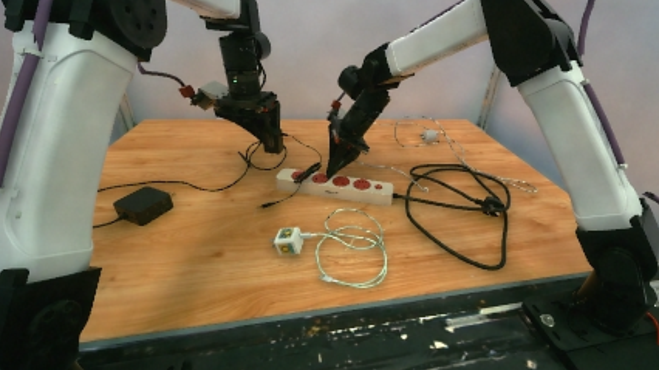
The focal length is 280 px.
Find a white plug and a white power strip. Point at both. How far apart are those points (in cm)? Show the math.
White plug: at (290, 243), depth ≈ 43.3 cm
White power strip: at (345, 183), depth ≈ 58.8 cm
Gap across the image ≈ 11.0 cm
Depth gap = 58.8 - 43.3 = 15.5 cm
Straight-line distance = √(gap across the image² + depth gap²) = √(11.0² + 15.5²) = 19.0 cm
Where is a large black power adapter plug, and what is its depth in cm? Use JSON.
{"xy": [133, 211], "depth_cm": 47.0}
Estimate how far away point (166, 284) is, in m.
0.392
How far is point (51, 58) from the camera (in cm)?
21.5
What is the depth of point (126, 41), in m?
0.244
